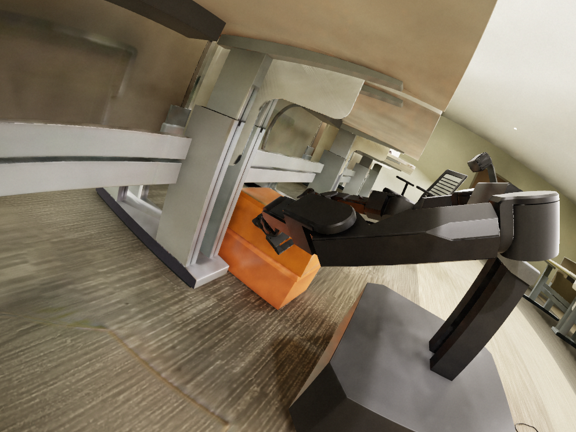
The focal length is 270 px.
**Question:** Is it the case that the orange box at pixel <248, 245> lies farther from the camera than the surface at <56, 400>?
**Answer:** yes

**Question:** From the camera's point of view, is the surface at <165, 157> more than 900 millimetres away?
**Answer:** no

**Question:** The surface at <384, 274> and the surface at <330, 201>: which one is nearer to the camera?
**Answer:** the surface at <330, 201>

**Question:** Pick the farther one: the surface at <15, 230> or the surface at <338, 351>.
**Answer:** the surface at <15, 230>

